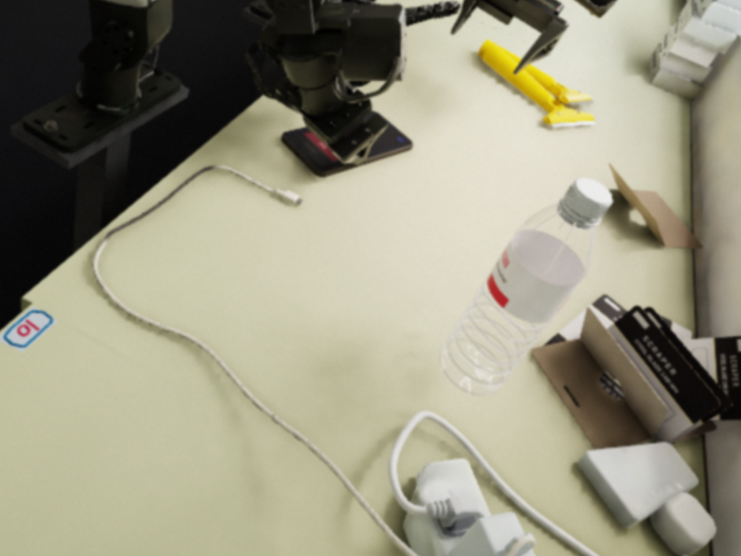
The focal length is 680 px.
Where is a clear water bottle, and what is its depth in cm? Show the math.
Location: (501, 339)
Endpoints: (484, 279), (550, 323)
Span in the image = sqrt((550 - 484)**2 + (323 - 279)**2) = 79 px
Actual span ~ 6.3 cm
Depth = focal length * actual span / span in the image = 680 * 6.3 / 79 = 54.2 cm
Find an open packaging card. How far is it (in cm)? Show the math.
Location: (637, 420)
Endpoints: (568, 410), (632, 363)
Span in the image = sqrt((632 - 568)**2 + (410 - 363)**2) = 79 px
Actual span ~ 7.3 cm
Depth = focal length * actual span / span in the image = 680 * 7.3 / 79 = 62.8 cm
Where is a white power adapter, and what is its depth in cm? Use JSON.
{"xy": [625, 478], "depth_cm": 57.6}
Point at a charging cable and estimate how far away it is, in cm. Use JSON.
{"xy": [523, 540], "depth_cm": 39.5}
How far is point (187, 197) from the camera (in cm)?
72.7
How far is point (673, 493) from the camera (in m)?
0.576
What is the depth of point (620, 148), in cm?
106.7
